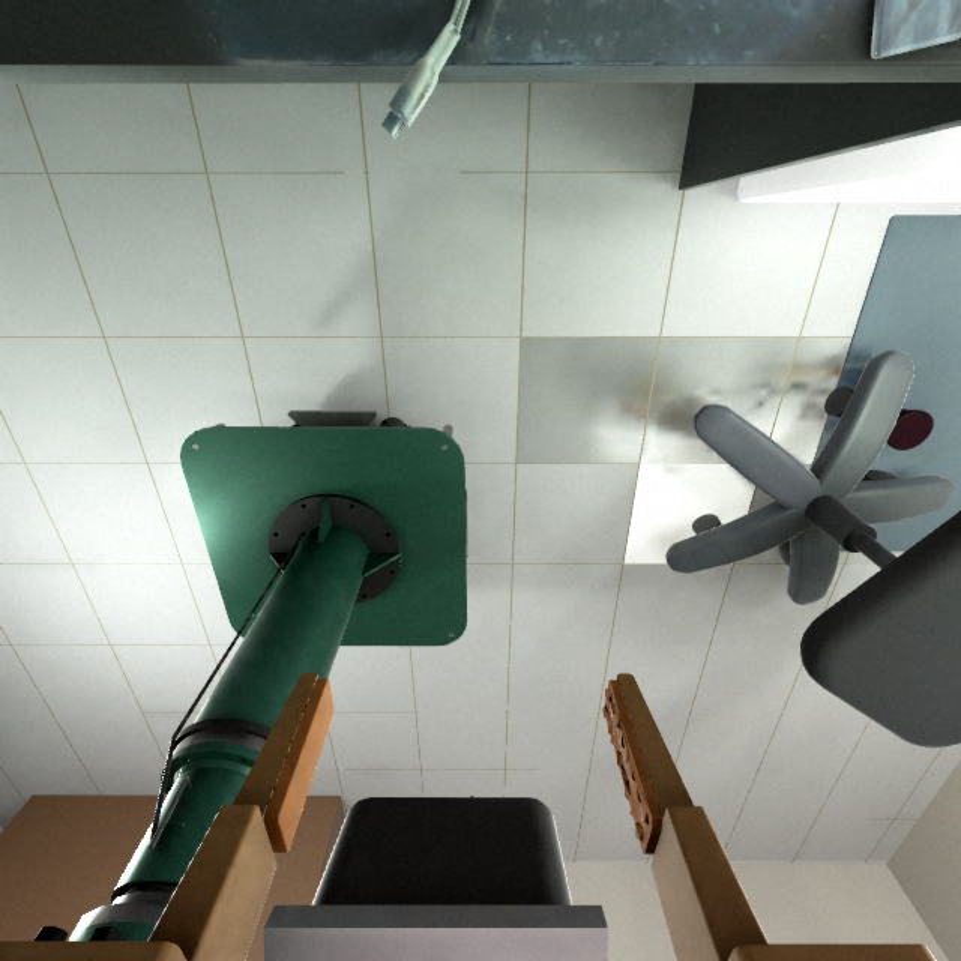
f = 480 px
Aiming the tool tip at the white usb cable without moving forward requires two centimetres to the left and sixteen centimetres up.
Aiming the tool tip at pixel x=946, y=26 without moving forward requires seventeen centimetres to the right and eighteen centimetres up.
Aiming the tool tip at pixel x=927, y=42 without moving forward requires seventeen centimetres to the right and eighteen centimetres up.
